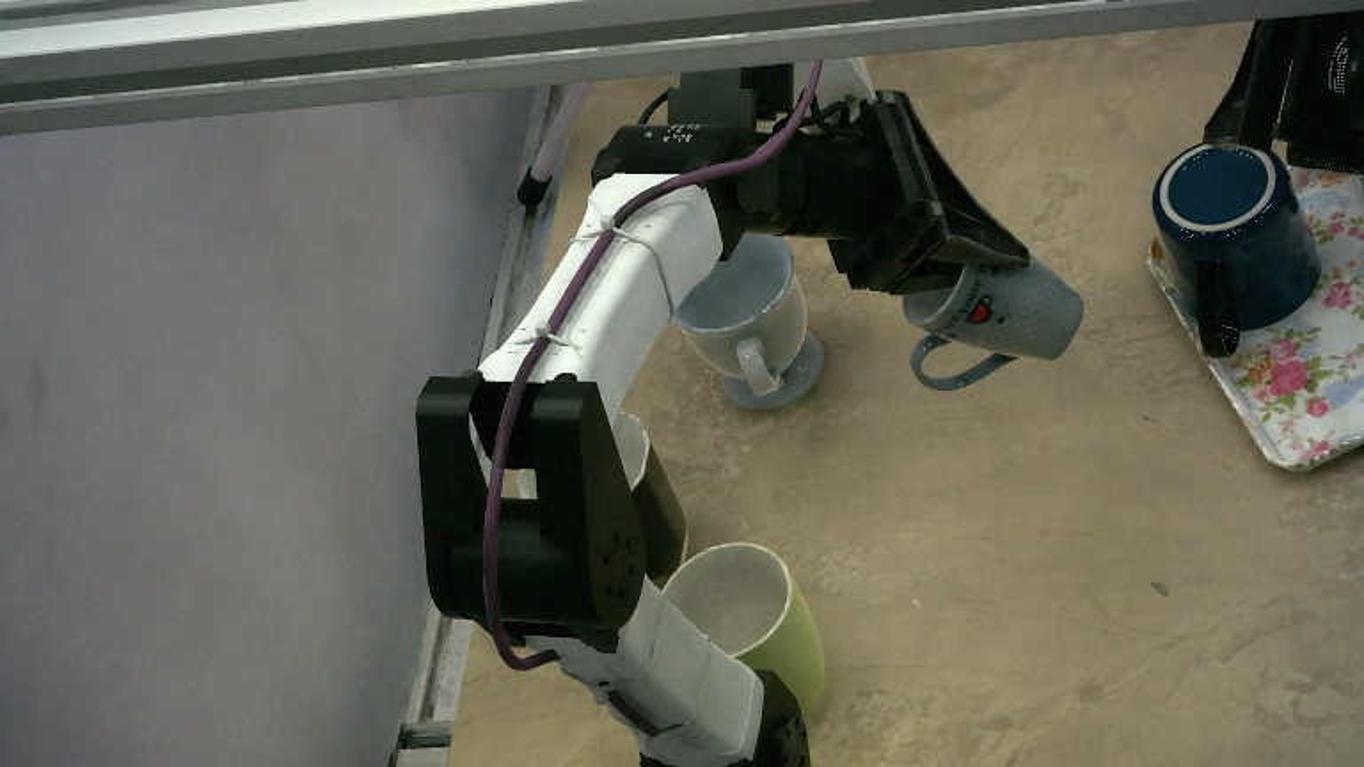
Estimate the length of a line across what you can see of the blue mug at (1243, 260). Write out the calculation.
Physical span ≈ 11.7 cm
Edges: (1195, 145), (1271, 324)
Span in pixels = √((1271 - 1195)² + (324 - 145)²) = 194 px
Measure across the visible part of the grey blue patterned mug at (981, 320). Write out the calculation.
Physical span ≈ 9.2 cm
Edges: (923, 338), (1077, 293)
Span in pixels = √((1077 - 923)² + (338 - 293)²) = 160 px
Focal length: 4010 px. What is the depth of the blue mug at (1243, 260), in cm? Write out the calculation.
Distance = focal length × physical span / span in pixels = 4010 × 11.7 / 194 = 241.8 cm
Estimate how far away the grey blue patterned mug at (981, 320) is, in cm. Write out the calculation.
Distance = focal length × physical span / span in pixels = 4010 × 9.2 / 160 = 230.6 cm
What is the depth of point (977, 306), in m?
2.27
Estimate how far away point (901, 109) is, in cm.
225.3
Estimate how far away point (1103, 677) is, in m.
2.30
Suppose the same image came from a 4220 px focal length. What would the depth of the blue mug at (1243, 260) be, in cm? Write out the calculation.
Distance = focal length × physical span / span in pixels = 4220 × 11.7 / 194 = 254.5 cm
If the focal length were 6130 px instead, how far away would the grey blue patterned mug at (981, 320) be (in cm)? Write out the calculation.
Distance = focal length × physical span / span in pixels = 6130 × 9.2 / 160 = 352.5 cm
